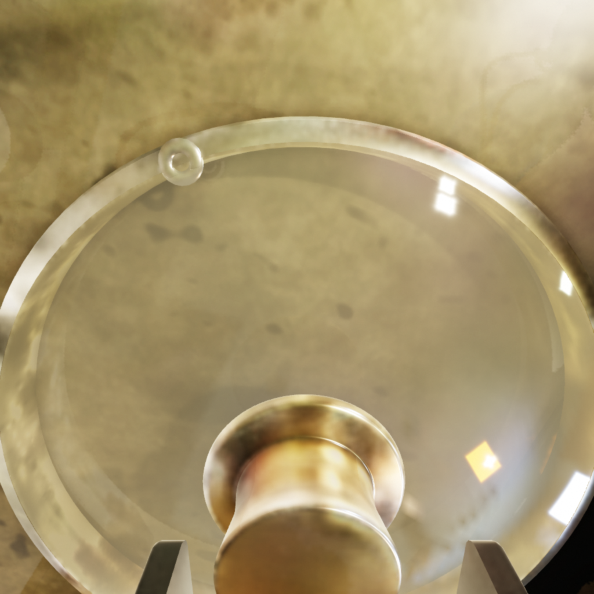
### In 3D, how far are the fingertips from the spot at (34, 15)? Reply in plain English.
Right now, the spot at (34, 15) is 15.0 cm from the gripper tips.

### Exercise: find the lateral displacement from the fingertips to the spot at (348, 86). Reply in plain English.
I need to move sideways to line up with the spot at (348, 86), and the move is 0.8 cm right.

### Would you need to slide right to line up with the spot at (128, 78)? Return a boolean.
False

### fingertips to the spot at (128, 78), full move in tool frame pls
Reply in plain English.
The TCP reaches the spot at (128, 78) after a tool-frame translation of 5.1 cm left, 10.7 cm up and 4.9 cm forward.

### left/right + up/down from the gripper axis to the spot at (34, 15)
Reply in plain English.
The alignment correction needed for the spot at (34, 15) in the gripper's frame is 7.2 cm left and 12.1 cm up.

